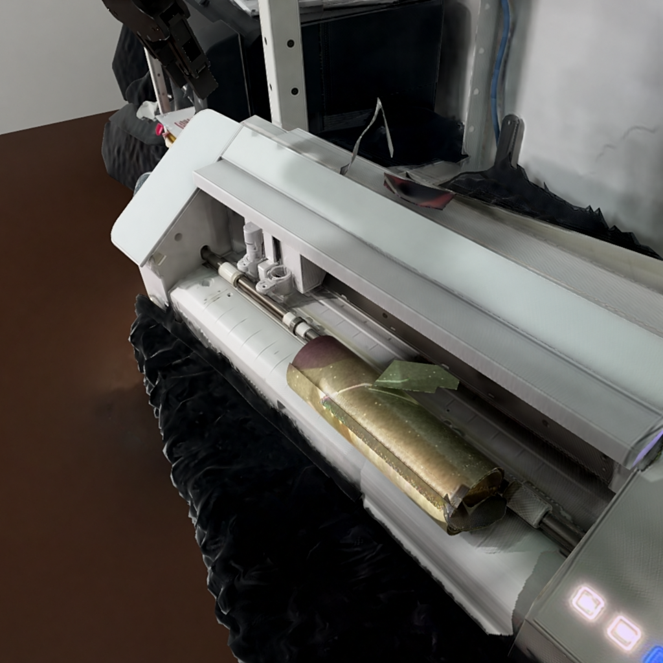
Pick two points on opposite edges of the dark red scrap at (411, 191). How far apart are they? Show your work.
Actual span ≈ 5.3 cm
Opposite edges: (383, 183), (448, 203)
Span in pixels = √((448 − 383)² + (203 − 183)²) = 68 px
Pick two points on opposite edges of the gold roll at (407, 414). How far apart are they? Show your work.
Actual span ≈ 16.9 cm
Opposite edges: (322, 335), (506, 506)
Span in pixels = √((506 − 322)² + (506 − 335)²) = 251 px
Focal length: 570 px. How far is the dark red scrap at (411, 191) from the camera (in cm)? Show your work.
Depth = focal length × actual span / span in pixels = 570 × 5.3 / 68 = 44.4 cm
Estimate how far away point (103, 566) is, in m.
1.224
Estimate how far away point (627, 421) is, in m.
0.282
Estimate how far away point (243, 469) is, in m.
0.445
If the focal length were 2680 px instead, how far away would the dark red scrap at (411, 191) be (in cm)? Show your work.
Depth = focal length × actual span / span in pixels = 2680 × 5.3 / 68 = 208.9 cm
